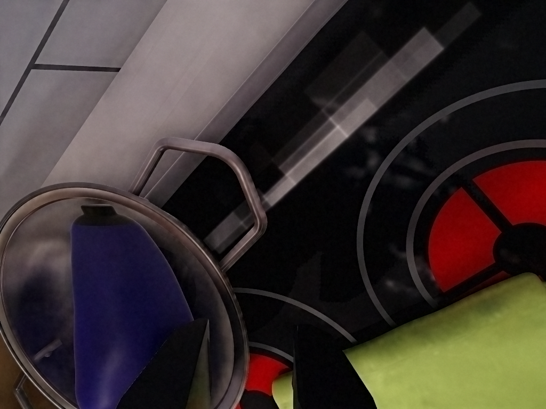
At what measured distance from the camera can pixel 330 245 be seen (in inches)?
4.89

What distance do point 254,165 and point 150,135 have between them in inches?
1.62

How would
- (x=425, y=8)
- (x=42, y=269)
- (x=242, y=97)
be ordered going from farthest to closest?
(x=42, y=269) → (x=242, y=97) → (x=425, y=8)

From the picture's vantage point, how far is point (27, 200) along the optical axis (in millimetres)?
114

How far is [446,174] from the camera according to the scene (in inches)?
4.25

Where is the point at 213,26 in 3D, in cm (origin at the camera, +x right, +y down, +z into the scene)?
(-1.8, -5.5, 11.8)

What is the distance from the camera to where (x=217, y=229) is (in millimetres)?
135

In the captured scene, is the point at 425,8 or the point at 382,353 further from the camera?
the point at 382,353

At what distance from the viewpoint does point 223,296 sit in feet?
0.343

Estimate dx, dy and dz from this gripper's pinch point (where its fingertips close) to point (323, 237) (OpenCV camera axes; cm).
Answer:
(2.2, -3.1, 1.2)

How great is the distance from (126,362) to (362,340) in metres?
0.076

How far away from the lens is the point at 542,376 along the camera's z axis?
0.351 ft

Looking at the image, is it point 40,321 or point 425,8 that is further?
point 40,321

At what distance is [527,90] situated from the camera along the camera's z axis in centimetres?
9.7

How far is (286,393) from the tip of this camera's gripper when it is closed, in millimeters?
36

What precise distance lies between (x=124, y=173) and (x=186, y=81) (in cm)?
4.4

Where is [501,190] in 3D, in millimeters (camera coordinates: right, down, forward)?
(63, -4, 105)

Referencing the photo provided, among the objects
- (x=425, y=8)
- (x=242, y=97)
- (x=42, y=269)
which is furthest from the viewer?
(x=42, y=269)

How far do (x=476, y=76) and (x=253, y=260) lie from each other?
0.087m

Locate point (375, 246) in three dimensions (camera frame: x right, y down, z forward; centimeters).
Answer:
(3.2, 1.3, 12.0)

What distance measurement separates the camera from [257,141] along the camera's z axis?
0.121 m

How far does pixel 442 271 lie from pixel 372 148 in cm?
4.3

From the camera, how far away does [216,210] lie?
0.434ft

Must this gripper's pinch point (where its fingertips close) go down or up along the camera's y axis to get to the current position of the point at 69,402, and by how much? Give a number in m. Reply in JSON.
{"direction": "down", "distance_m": 0.031}

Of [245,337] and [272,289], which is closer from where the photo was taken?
[245,337]

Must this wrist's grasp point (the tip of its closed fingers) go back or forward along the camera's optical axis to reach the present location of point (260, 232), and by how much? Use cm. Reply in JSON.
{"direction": "back", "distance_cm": 1.8}

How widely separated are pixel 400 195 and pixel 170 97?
0.267ft
